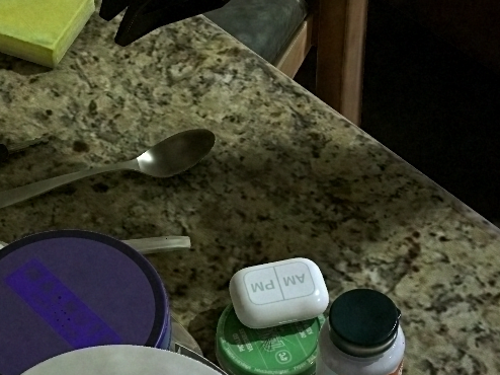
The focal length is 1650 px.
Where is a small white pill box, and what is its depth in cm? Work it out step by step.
Position in the image: (279, 284)
Edges: (232, 302), (324, 284)
Apparent size = sqrt((324 - 232)**2 + (302 - 284)**2) = 94 px
Real size ~ 5.9 cm
Depth = focal length * real size / apparent size = 1650 * 5.9 / 94 = 103.6 cm
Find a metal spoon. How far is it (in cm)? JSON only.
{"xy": [161, 166], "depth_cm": 116.1}
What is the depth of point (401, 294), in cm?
108.1
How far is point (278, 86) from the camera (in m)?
1.198
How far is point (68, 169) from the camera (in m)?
1.169
